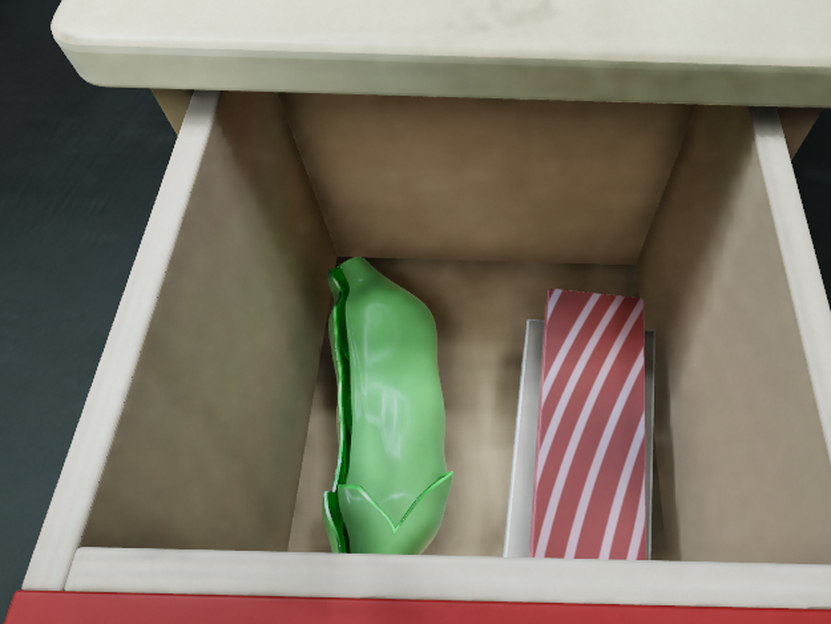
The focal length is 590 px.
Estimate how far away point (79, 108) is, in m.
0.246
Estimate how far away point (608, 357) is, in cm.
14.7
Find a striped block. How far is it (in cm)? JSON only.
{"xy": [606, 367], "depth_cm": 14.5}
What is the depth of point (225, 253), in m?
0.117
